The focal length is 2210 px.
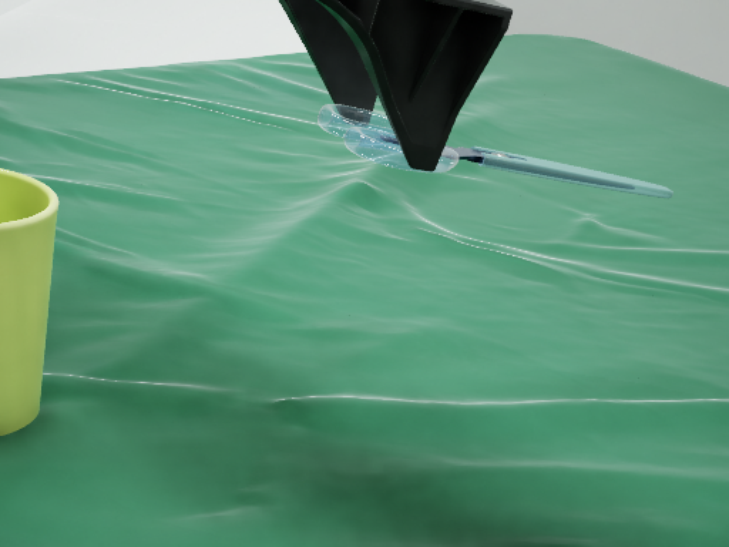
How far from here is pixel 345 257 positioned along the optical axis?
1.164m

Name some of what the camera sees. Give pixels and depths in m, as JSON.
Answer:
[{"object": "scissors", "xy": [375, 133], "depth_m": 0.953}]

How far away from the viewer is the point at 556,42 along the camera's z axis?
1.726m

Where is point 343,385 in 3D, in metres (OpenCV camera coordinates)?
(-0.009, 0.051, 1.004)

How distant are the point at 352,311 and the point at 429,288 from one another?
0.057m

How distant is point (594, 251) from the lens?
1.235 metres

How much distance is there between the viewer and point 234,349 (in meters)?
1.028

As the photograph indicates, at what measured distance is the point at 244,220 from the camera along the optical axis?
1213 millimetres

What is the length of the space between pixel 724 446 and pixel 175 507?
26.6 cm

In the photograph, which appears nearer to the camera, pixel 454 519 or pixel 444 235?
pixel 454 519

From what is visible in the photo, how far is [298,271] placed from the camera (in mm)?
1131

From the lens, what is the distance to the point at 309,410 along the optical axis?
960 millimetres

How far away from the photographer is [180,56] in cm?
164.3

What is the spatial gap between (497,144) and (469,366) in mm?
396

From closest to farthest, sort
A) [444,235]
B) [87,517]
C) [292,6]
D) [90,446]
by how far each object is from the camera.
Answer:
[87,517] < [90,446] < [292,6] < [444,235]

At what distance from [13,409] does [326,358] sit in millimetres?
186

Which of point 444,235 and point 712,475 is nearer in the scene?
point 712,475

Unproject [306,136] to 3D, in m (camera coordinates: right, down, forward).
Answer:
(-0.036, -0.086, 1.384)
